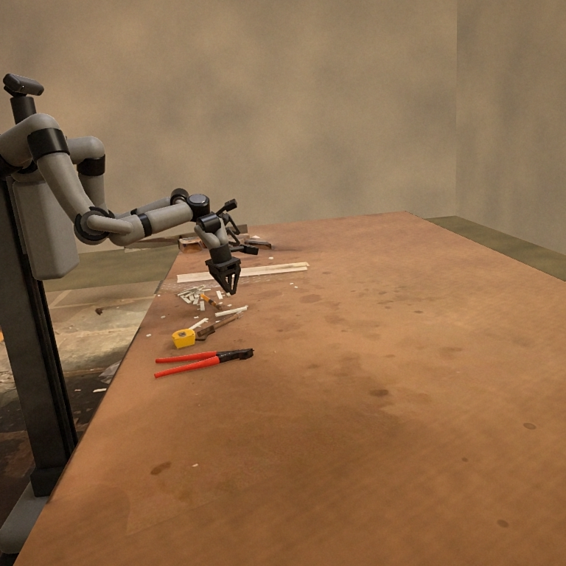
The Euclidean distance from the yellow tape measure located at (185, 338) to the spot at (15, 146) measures 0.63 m.
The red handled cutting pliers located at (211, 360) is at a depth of 1.13 m.
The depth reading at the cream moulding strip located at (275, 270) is 1.82 m.
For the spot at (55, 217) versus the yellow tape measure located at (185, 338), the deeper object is the spot at (55, 217).
